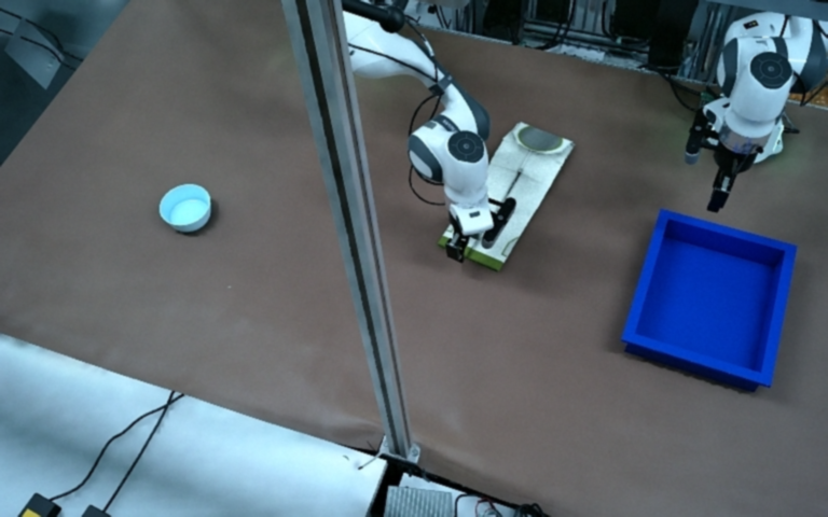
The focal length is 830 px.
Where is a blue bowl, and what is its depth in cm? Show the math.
Position in the image: (179, 205)
Opposite edges: (159, 207), (210, 207)
Apparent size = 210 − 159 = 51 px
True size ≈ 11.7 cm
Distance = focal length × true size ÷ apparent size = 830 × 11.7 ÷ 51 = 190.4 cm
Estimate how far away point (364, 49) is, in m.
1.576
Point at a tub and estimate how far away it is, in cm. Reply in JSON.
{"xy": [690, 284], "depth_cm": 181.0}
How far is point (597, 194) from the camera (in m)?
1.962
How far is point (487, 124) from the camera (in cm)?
166.0
